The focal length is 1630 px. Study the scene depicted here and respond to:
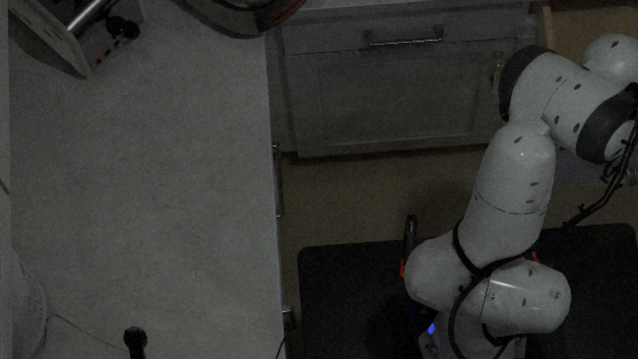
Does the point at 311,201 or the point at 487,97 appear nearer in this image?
the point at 487,97

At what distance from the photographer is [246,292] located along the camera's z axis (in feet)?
8.810

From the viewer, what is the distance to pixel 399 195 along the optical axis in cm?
371.8

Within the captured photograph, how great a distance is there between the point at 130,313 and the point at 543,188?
75.9cm

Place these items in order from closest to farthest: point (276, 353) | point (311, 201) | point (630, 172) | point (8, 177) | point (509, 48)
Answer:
point (8, 177), point (276, 353), point (630, 172), point (509, 48), point (311, 201)

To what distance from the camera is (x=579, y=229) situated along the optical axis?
2904 millimetres

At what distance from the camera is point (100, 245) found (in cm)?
272.0

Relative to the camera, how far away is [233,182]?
274.8 centimetres

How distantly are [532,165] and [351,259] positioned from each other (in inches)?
26.74

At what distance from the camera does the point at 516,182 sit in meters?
2.292

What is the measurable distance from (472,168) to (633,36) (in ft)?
2.620

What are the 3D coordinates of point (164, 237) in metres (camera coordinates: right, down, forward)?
(-0.259, 0.097, 2.721)

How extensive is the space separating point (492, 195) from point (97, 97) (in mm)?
812

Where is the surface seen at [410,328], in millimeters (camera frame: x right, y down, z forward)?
(160, 261, 2835)

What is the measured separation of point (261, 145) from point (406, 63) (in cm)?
51.9

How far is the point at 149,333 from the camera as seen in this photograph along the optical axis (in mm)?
2669

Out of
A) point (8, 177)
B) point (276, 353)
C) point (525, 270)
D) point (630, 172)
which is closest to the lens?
point (8, 177)

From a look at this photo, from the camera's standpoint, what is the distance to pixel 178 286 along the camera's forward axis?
2693 mm

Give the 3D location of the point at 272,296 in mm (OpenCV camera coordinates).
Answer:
(-76, 193, 2682)

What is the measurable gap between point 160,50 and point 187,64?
56 mm

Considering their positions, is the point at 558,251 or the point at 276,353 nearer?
the point at 276,353

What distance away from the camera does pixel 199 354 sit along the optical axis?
2655 mm

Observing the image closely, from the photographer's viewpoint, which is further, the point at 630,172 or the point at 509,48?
the point at 509,48
